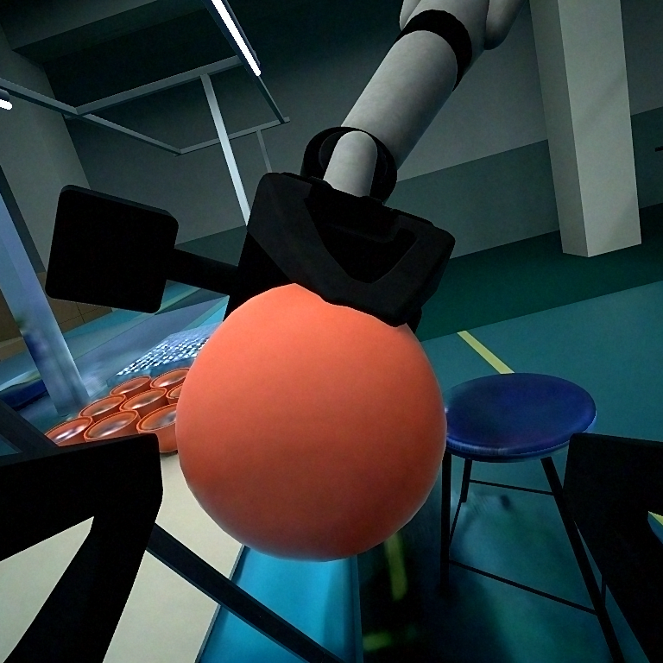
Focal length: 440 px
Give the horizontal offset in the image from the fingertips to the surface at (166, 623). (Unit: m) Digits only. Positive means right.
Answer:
-0.093
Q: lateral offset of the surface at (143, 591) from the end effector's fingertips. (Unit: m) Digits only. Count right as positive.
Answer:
-0.117
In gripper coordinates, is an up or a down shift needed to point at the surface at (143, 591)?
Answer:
down
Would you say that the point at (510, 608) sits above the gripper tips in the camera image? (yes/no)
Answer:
No
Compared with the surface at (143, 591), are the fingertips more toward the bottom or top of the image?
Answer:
Top
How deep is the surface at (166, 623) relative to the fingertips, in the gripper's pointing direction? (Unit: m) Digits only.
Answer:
0.116
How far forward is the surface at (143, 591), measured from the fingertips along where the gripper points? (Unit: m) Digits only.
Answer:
0.143
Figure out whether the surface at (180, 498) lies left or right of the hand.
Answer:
left
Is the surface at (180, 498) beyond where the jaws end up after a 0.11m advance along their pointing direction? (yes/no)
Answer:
Yes
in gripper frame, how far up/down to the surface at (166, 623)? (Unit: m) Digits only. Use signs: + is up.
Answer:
-0.162
